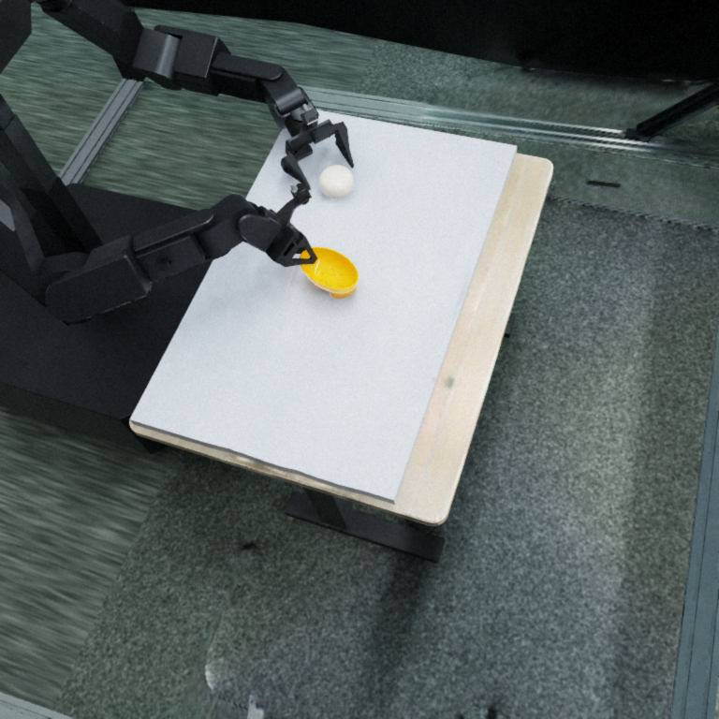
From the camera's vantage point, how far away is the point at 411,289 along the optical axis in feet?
4.994

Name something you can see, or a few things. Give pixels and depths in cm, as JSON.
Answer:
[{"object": "orange bowl", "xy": [331, 266], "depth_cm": 154.2}]

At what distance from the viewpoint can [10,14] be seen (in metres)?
1.355

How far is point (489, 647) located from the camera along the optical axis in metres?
1.741

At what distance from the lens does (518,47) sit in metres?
2.489

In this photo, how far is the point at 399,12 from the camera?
2563 millimetres

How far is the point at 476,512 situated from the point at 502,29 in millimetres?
1490

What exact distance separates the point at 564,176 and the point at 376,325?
111.5 centimetres

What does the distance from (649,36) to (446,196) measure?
1145 millimetres

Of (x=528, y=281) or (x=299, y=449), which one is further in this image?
(x=528, y=281)

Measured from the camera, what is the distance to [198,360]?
150.3cm

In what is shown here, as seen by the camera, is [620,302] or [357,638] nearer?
[357,638]

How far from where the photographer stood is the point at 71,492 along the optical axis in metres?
2.040

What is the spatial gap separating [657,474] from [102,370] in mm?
1327

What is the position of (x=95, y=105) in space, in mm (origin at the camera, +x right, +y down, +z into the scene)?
(-894, -859, 2730)

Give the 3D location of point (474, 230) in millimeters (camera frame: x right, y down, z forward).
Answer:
(223, -250, 1571)

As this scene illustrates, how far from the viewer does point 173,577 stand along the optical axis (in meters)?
1.902
